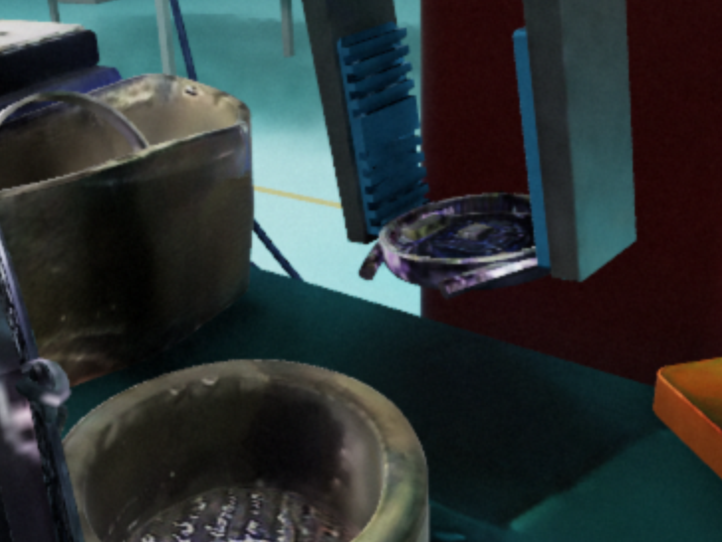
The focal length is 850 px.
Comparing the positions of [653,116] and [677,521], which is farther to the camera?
[653,116]

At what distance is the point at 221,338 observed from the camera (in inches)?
13.15

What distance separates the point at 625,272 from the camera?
367 mm

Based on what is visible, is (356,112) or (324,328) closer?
(356,112)

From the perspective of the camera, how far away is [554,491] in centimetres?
26.1

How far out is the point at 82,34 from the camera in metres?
0.349

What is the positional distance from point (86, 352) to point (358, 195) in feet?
0.492

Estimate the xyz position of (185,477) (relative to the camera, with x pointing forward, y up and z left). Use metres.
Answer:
(0.248, -0.060, 0.052)

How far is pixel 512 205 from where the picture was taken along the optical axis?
0.677ft

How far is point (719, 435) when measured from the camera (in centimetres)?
26.5

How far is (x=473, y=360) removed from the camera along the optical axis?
321mm

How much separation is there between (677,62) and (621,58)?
17.4 cm

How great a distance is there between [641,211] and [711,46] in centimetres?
6.8

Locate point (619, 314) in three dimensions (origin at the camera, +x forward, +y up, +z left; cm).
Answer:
(37.7, -1.7, -10.4)

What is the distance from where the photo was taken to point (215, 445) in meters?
0.248

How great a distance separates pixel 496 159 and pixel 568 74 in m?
0.221

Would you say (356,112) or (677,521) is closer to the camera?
(356,112)
